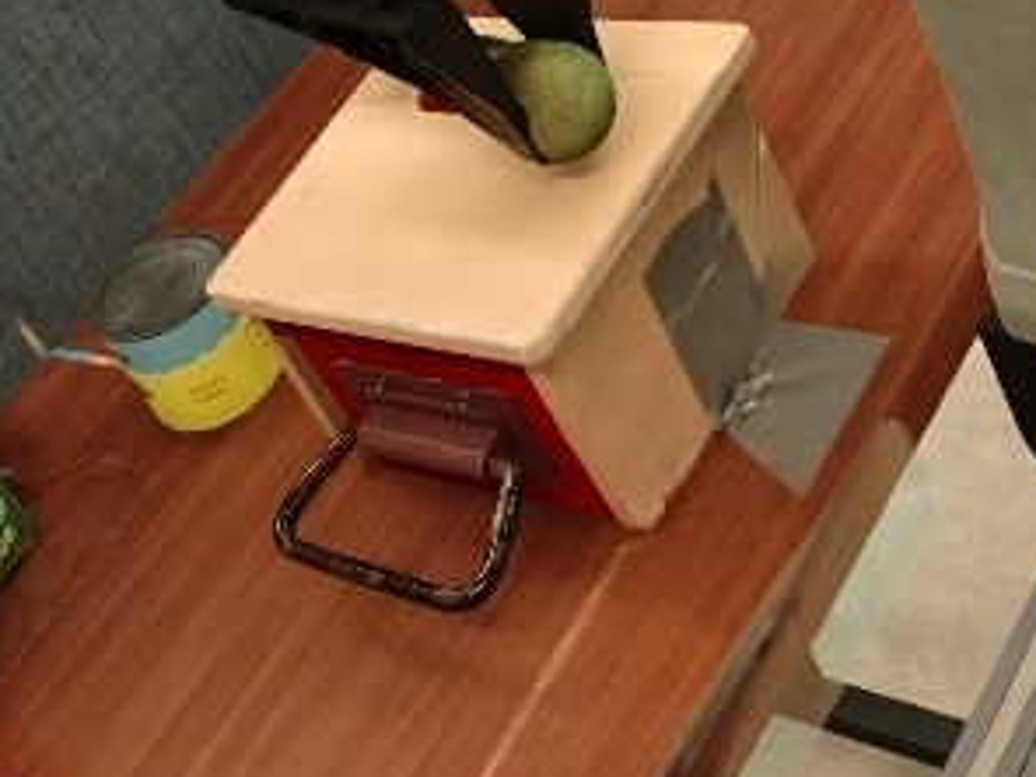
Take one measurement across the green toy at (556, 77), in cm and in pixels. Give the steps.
Real size ~ 4.0 cm
Edge pixels: (536, 38), (594, 150)
Size in pixels = sqrt((594 - 536)**2 + (150 - 38)**2) = 126 px
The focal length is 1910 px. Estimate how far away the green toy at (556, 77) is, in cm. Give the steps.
Distance = focal length * real size / size in pixels = 1910 * 4.0 / 126 = 60.6 cm
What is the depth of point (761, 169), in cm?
67.3
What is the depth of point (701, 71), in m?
0.640
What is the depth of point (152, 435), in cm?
79.9
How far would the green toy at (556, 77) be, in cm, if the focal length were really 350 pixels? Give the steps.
Distance = focal length * real size / size in pixels = 350 * 4.0 / 126 = 11.1 cm
